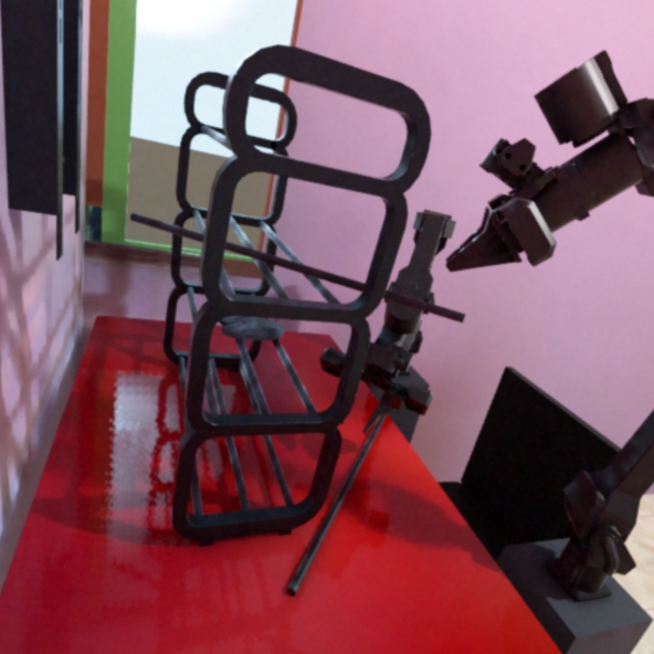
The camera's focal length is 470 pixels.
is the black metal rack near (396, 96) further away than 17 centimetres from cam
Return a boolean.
True

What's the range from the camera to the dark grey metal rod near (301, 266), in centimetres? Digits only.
58.9

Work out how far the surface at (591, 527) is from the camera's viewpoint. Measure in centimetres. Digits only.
56.6

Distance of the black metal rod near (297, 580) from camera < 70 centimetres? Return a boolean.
True

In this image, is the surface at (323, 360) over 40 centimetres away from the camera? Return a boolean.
True

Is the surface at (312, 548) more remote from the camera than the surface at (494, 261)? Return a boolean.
True

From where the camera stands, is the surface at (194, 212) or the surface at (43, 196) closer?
surface at (43, 196)

